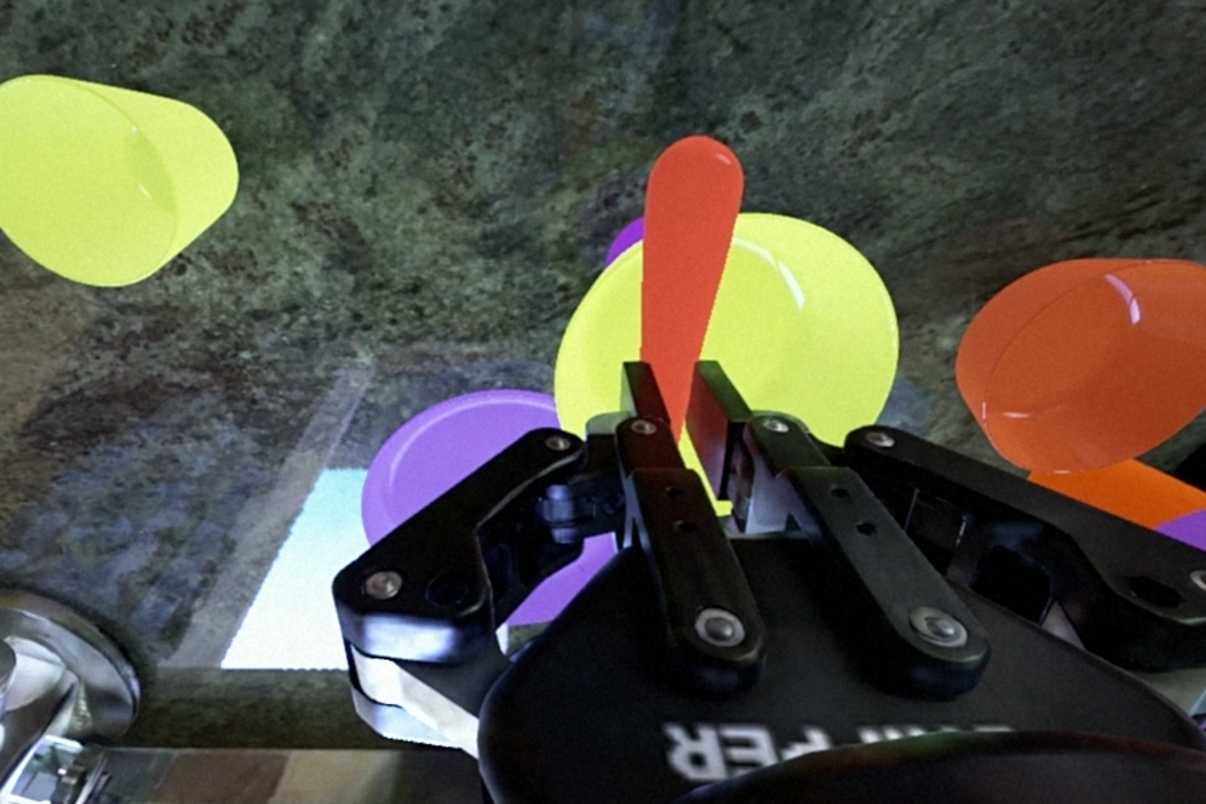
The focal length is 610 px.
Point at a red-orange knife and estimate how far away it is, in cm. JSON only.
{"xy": [690, 184], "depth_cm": 14.0}
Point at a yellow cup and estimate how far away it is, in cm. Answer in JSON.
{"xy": [73, 156], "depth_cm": 27.3}
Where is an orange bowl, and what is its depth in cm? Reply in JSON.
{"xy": [1069, 407], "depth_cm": 36.1}
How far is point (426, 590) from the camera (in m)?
0.086
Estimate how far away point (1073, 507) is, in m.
0.098
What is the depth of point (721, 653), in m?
0.070
